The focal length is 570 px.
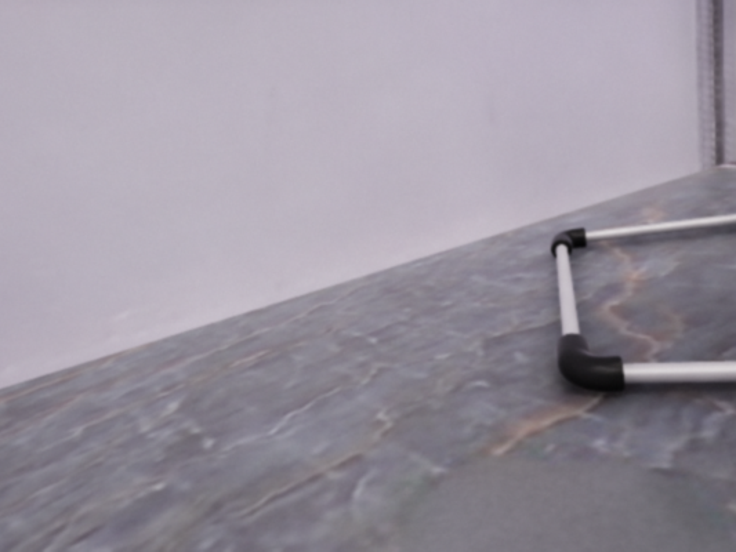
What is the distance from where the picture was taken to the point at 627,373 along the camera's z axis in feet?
0.505

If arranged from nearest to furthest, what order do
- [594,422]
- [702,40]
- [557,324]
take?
1. [594,422]
2. [557,324]
3. [702,40]

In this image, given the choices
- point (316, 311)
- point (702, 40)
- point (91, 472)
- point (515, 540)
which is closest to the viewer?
point (515, 540)

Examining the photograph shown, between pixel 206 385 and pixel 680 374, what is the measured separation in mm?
162

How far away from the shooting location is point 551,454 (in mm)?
138

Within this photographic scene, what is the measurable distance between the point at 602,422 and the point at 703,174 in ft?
1.109

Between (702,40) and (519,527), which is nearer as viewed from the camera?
(519,527)

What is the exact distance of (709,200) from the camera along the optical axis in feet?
1.099

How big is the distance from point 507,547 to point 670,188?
1.134ft

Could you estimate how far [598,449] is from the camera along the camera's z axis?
0.137 meters

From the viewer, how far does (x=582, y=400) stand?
15.8 centimetres

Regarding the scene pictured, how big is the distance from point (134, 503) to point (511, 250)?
8.92 inches

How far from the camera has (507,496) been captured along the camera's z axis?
0.419 feet

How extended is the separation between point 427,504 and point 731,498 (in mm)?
63

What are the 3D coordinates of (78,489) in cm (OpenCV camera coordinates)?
(-8.3, 6.1, 16.7)

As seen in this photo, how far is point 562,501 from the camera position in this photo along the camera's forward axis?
0.123 metres

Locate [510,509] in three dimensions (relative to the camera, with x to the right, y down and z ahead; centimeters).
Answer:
(3.1, 5.1, 12.3)

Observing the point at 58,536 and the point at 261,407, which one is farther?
the point at 261,407

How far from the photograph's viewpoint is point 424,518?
4.98 inches

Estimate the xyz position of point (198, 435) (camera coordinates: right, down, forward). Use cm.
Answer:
(-5.4, 5.1, 18.3)

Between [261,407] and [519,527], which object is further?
[261,407]

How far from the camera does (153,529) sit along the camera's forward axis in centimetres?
14.2
